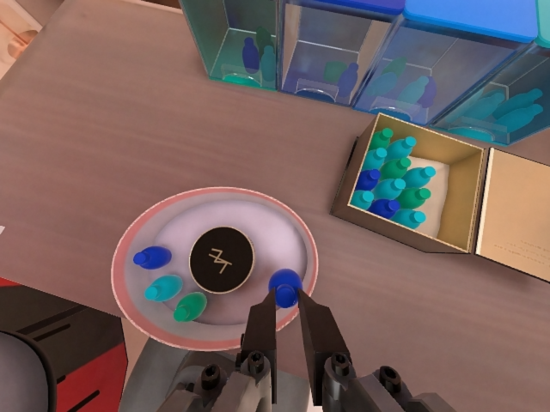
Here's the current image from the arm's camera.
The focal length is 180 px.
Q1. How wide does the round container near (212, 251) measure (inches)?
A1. 3 inches

